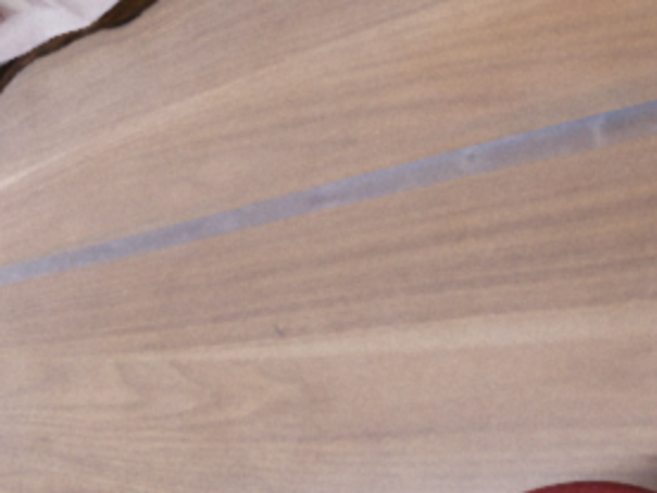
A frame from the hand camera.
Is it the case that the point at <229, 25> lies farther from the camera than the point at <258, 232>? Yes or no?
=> Yes.
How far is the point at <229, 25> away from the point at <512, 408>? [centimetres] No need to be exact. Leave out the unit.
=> 33
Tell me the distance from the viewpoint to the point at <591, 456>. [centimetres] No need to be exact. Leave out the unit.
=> 26
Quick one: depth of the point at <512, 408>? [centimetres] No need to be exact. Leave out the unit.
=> 28
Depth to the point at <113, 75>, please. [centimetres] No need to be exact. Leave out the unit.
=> 59
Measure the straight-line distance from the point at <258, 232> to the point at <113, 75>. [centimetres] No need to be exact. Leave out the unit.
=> 26
